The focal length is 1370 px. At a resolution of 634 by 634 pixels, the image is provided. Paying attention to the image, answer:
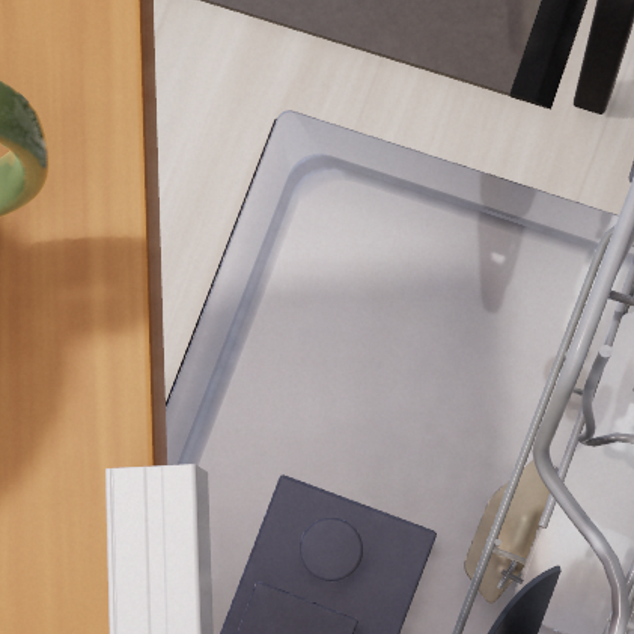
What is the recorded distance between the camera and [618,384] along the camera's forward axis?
0.771 meters

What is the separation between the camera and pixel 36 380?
0.336m

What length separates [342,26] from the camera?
1.145 m

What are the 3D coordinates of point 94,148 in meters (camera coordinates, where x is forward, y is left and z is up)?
(0.348, 0.056, 0.042)

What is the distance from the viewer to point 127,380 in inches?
13.17

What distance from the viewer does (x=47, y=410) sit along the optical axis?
335mm

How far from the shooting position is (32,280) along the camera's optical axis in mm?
342

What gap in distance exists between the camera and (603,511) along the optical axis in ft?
2.486

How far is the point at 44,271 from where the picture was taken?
34.2 cm

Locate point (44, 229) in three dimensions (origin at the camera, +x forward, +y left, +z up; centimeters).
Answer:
(34.4, 6.8, 2.2)

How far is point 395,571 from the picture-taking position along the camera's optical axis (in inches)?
31.60

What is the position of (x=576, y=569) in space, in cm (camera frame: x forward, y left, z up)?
(75.2, -14.2, -13.9)
